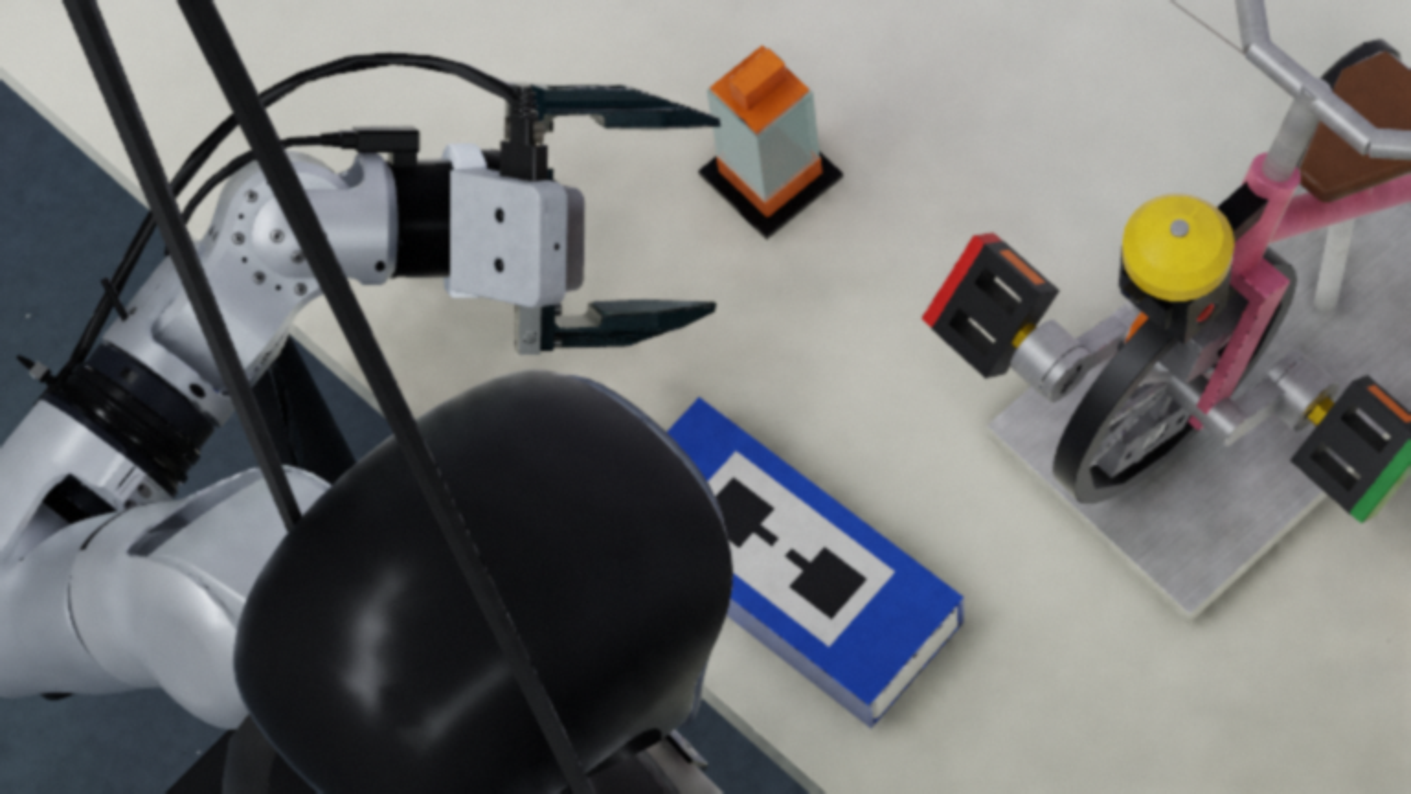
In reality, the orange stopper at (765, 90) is 3 centimeters wide.
